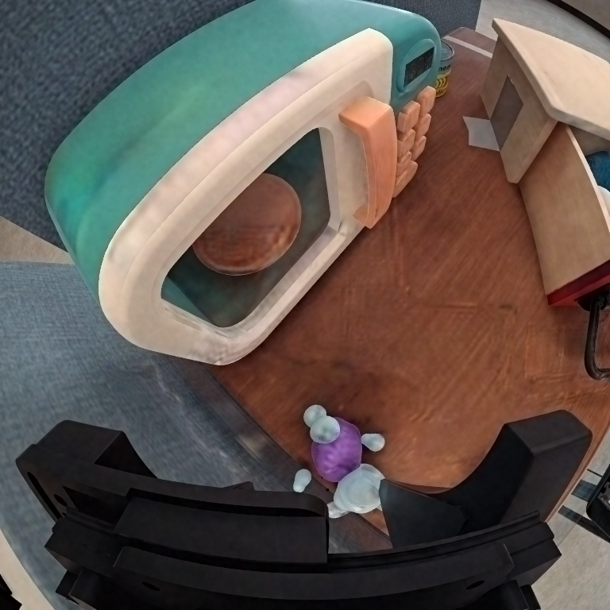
distance camera to the teal toy microwave at (160, 214) = 7.4 cm
viewer distance to the wooden drawer box at (547, 64) = 12.9 cm
the spot at (231, 388) z-depth = 21.3 cm
the teal toy microwave at (160, 214) → the wooden drawer box at (547, 64) length = 28.7 cm
